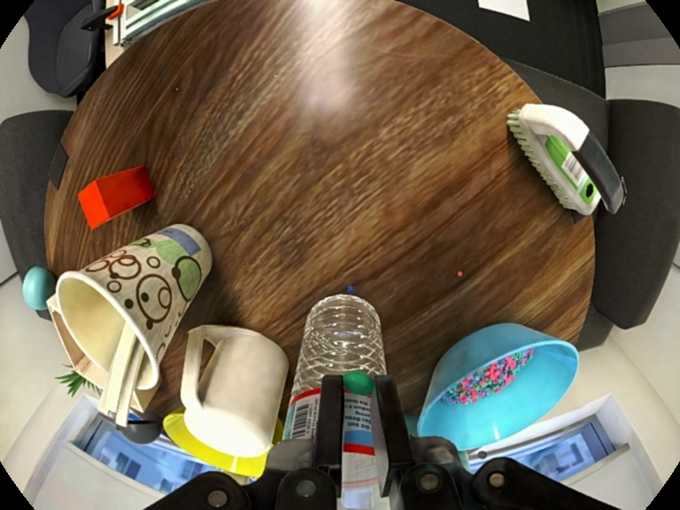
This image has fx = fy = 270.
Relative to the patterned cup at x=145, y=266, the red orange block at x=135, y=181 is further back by 3.3 cm.
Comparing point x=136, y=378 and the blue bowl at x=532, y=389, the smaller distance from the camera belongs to point x=136, y=378.
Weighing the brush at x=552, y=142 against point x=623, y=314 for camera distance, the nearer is the brush at x=552, y=142.
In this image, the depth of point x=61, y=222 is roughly 20.5 cm.
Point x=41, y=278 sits 20.8 cm from the camera.
